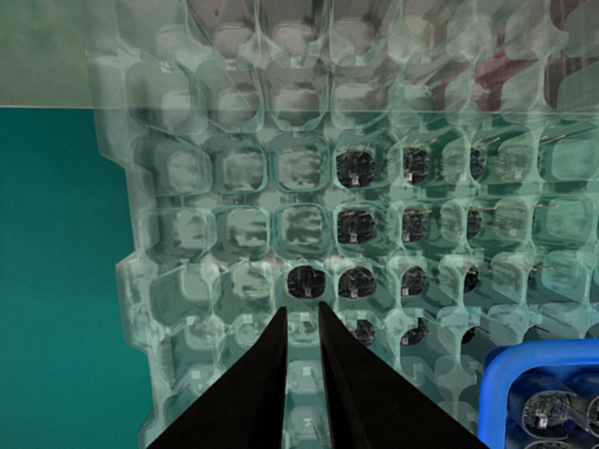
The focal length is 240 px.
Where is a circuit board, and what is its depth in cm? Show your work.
Pixel: (357, 233)
Edge pixels: (356, 209), (356, 243)
Size in pixels = 243 - 209 = 34 px
Real size ≈ 2.0 cm
Distance = focal length * real size / size in pixels = 240 * 2.0 / 34 = 14.1 cm
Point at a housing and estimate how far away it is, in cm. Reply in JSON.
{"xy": [519, 392], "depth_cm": 11.1}
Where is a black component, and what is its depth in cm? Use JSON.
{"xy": [416, 160], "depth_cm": 13.1}
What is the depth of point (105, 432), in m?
0.155
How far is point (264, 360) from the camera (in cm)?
6.5
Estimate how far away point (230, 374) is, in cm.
6.0
